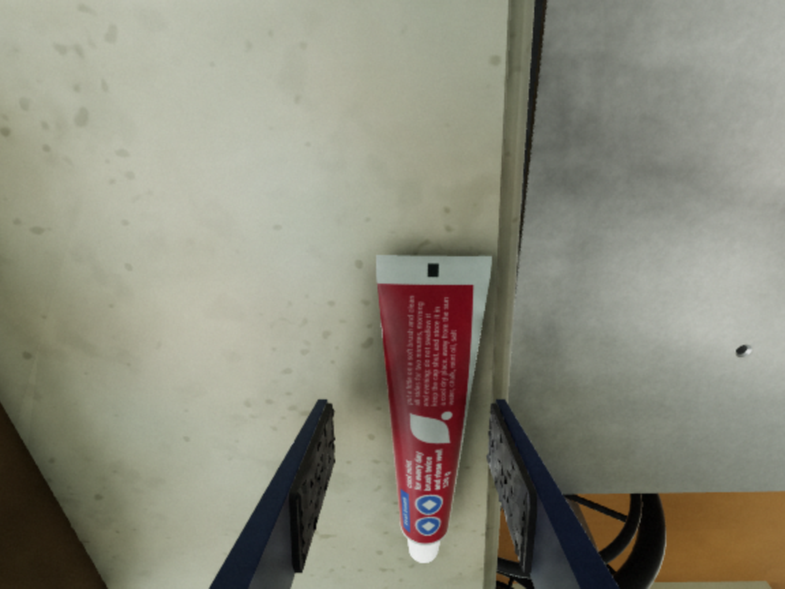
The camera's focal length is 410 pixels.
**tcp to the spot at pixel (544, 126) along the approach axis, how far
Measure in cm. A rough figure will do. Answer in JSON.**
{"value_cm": 13}

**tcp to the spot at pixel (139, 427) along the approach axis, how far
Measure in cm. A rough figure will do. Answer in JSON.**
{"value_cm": 2}

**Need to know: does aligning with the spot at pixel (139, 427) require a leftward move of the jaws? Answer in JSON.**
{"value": true}

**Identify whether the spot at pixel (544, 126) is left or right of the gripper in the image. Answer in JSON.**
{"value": "right"}

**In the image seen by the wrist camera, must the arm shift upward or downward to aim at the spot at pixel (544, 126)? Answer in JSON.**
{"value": "up"}

